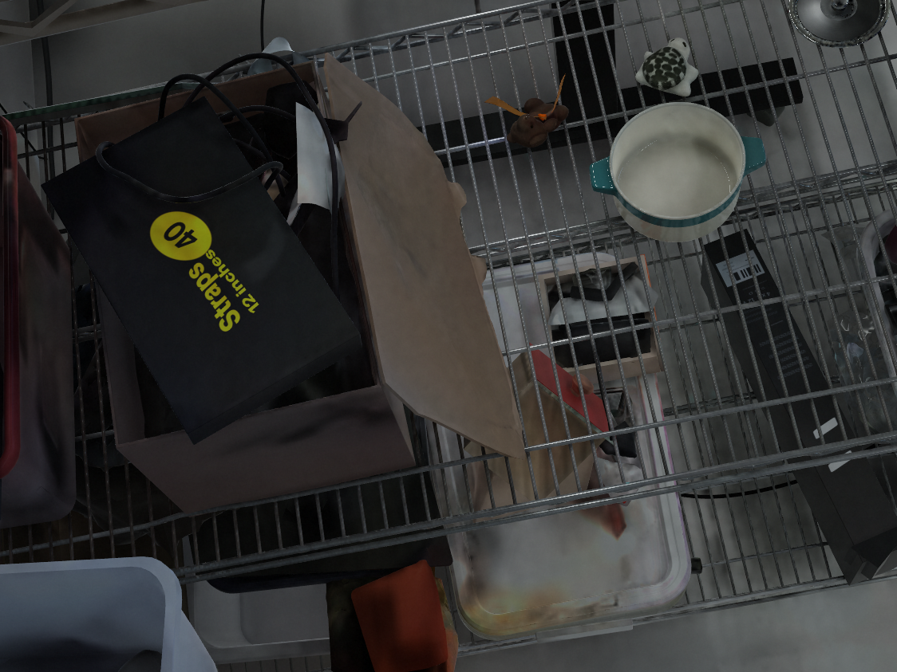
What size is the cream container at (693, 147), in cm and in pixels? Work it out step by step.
Actual span ≈ 13.4 cm
Edge pixels: (633, 228), (714, 110)
Apparent span = √((714 - 633)² + (228 - 110)²) = 143 px
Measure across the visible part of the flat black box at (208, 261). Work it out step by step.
Actual span ≈ 15.5 cm
Edge pixels: (117, 315), (283, 217)
Apparent span = √((283 - 117)² + (315 - 217)²) = 193 px
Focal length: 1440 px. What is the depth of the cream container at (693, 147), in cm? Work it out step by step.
Depth = focal length × actual span / apparent span = 1440 × 13.4 / 143 = 134.9 cm
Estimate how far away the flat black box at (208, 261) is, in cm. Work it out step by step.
Depth = focal length × actual span / apparent span = 1440 × 15.5 / 193 = 115.6 cm
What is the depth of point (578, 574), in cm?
171.3
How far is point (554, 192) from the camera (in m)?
2.222
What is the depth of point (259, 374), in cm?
112.6
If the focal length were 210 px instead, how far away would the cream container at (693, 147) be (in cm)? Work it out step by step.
Depth = focal length × actual span / apparent span = 210 × 13.4 / 143 = 19.7 cm
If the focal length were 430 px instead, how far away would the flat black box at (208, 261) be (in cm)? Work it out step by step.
Depth = focal length × actual span / apparent span = 430 × 15.5 / 193 = 34.5 cm
